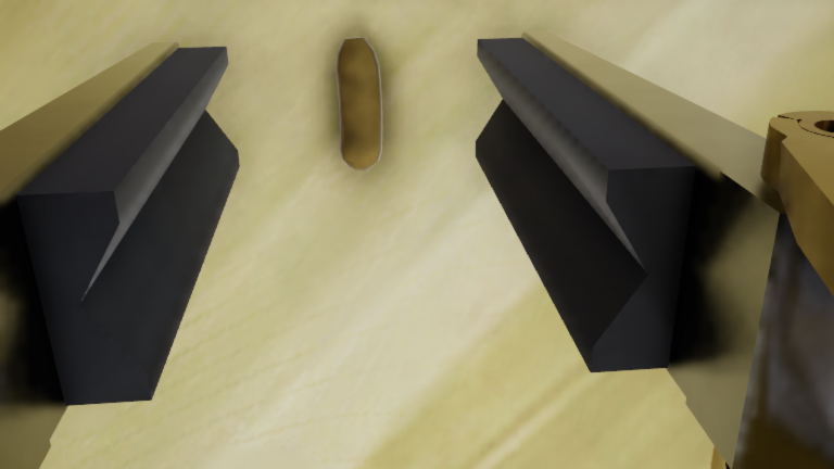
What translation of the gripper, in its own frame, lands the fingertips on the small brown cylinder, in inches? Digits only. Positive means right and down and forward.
[+0.0, +0.3, +0.7]
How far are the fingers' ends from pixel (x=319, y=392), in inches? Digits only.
2.9
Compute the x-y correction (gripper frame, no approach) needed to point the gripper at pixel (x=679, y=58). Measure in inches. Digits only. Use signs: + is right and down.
[+2.6, -0.1]
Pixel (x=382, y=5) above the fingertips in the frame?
yes
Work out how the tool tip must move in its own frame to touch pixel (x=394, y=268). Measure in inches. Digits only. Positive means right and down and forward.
[+0.3, +1.6, +0.8]
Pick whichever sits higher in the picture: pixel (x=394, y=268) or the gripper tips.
the gripper tips
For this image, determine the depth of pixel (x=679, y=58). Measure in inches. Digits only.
6.2
